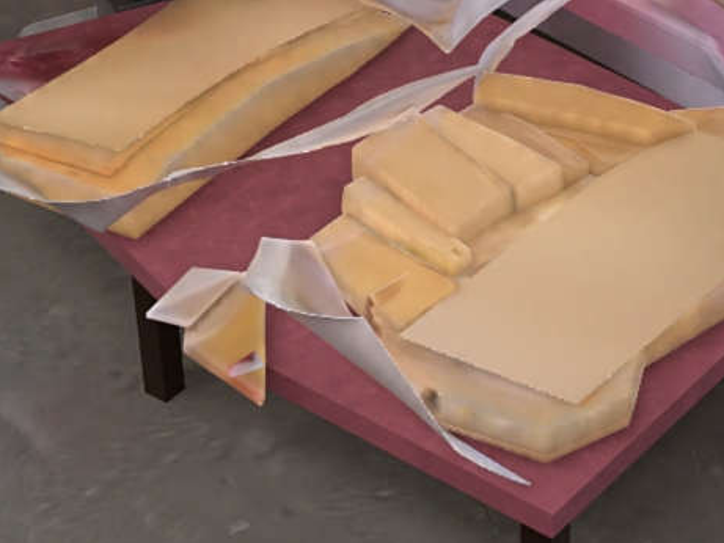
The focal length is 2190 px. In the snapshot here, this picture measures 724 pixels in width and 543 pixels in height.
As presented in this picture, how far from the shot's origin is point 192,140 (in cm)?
324.8

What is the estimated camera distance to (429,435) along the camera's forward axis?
111.20 inches

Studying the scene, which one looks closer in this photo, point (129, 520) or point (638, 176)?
point (638, 176)

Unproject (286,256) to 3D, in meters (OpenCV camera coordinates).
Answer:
(-0.105, -0.021, 3.051)

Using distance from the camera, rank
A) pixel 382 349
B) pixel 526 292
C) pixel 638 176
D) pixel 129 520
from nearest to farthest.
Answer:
pixel 382 349 < pixel 526 292 < pixel 638 176 < pixel 129 520

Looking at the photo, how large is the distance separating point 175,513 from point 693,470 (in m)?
0.83

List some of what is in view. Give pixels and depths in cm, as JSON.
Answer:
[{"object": "tan sheet", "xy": [182, 55], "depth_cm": 349.1}, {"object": "plastic bag", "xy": [288, 267], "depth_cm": 302.5}, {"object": "packet", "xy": [366, 256], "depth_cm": 307.8}]

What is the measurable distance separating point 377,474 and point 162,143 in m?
0.67

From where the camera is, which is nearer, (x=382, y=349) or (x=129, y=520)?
(x=382, y=349)

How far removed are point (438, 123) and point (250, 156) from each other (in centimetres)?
30.8

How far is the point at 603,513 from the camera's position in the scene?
11.300ft

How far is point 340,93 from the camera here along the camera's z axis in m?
3.50

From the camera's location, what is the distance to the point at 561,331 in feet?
9.53

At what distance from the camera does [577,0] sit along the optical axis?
11.798ft

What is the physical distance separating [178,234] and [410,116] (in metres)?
0.38

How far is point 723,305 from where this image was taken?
297.6cm

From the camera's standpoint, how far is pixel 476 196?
3.11 m

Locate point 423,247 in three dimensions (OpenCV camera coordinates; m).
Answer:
(0.085, -0.034, 3.043)
